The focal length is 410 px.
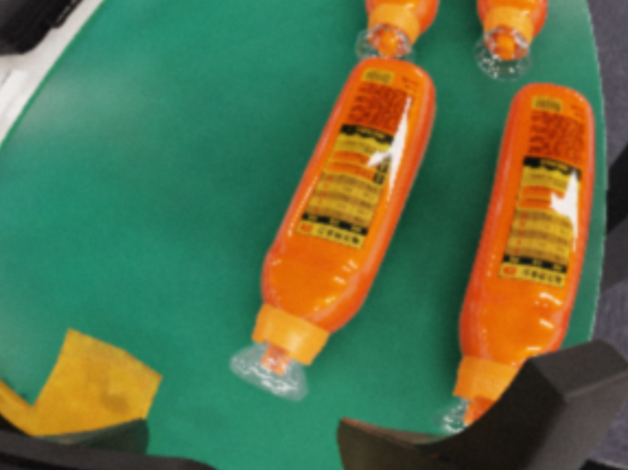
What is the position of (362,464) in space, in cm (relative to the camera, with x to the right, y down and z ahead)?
(1.8, 7.5, 12.1)

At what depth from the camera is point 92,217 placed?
16.44 inches

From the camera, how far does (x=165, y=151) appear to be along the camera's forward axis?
43.2 centimetres

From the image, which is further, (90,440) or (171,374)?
(171,374)

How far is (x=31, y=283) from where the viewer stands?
400mm

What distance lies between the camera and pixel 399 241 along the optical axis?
1.164 ft

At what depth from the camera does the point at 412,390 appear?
31.0cm

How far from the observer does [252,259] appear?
1.216 ft

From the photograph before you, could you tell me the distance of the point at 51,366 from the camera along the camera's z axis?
1.178 ft

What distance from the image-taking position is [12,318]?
0.387 metres

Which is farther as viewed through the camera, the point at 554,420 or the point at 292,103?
the point at 292,103

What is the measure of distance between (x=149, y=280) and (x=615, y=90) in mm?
1588

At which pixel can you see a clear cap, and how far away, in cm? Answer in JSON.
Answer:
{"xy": [259, 361], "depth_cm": 27.7}

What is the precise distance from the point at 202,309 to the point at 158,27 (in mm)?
431

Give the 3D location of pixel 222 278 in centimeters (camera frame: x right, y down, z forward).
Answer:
(-8.3, 4.1, 36.8)

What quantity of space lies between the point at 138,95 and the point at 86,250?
21.7cm

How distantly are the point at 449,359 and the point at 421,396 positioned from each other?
0.037 m

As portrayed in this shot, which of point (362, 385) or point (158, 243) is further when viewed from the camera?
point (158, 243)
